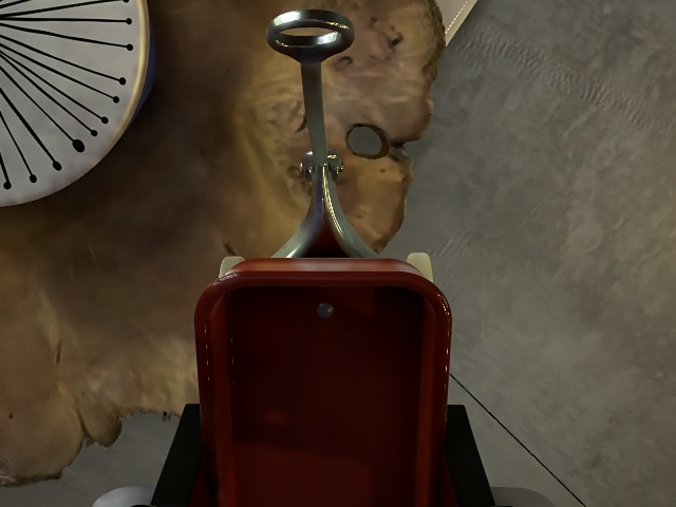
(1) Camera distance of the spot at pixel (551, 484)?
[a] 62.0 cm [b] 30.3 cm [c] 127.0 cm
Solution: [b] 30.3 cm
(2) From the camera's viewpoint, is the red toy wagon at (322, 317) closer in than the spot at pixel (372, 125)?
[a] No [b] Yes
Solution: [b] Yes
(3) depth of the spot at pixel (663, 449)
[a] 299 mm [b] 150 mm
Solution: [a] 299 mm
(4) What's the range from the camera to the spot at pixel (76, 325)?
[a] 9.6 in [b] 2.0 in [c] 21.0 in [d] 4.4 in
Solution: [a] 9.6 in
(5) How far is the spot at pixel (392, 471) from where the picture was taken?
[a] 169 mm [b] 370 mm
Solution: [a] 169 mm
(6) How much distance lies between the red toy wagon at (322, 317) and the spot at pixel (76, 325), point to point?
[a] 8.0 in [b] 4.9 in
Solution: [b] 4.9 in
